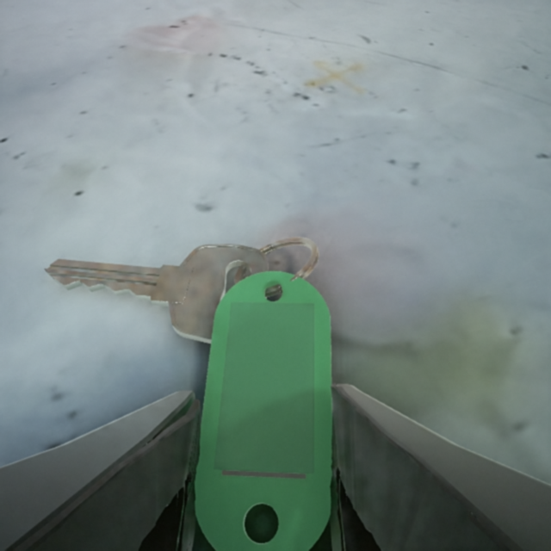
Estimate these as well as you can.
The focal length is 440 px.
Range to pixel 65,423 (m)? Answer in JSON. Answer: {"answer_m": 0.079}
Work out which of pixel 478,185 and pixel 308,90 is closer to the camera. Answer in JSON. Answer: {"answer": "pixel 478,185"}
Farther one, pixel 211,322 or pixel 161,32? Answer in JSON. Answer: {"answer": "pixel 161,32"}
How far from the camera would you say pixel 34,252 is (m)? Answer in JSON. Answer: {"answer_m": 0.104}
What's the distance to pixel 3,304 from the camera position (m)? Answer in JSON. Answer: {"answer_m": 0.095}
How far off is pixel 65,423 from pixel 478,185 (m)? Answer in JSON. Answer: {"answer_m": 0.115}
